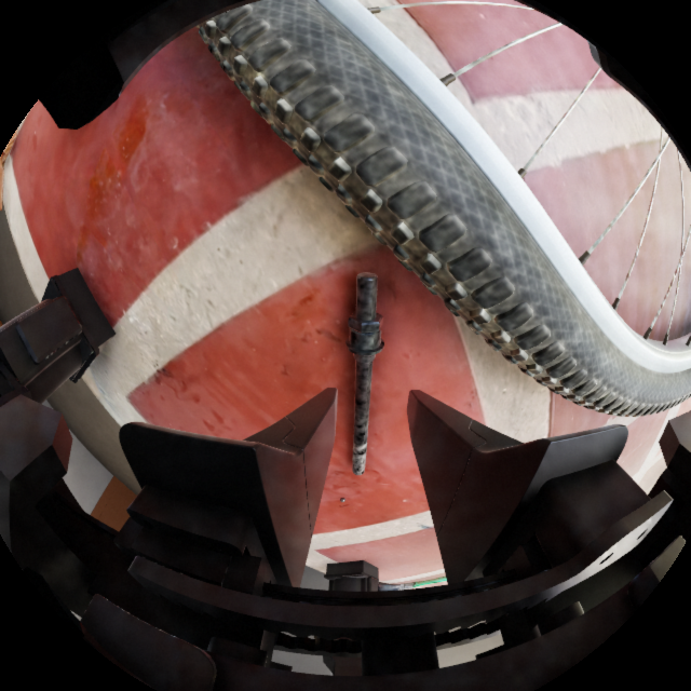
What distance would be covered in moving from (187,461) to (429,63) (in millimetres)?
163

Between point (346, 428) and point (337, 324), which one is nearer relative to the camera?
point (337, 324)

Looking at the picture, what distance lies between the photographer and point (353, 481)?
7.85 inches

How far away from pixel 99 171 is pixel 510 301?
221 millimetres

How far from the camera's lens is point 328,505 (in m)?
0.22

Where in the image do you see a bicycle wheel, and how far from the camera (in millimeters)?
[417,165], 59 millimeters

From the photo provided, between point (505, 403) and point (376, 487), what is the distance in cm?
12.3

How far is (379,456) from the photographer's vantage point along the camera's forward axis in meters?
0.18

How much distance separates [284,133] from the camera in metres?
0.07

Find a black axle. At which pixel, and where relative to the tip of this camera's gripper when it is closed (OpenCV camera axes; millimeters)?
[370, 322], offset (0, -33, 9)

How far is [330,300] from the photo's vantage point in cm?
12.9

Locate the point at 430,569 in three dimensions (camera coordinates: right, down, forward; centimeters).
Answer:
(15.2, 40.0, 35.2)

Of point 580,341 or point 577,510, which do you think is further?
point 580,341

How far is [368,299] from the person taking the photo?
0.11 m

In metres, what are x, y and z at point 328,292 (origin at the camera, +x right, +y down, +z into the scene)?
(-0.008, -0.025, 0.127)

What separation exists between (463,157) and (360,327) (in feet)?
0.26

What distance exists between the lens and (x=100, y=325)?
0.425 ft

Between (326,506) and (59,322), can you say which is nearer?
(59,322)

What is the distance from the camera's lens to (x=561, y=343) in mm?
80
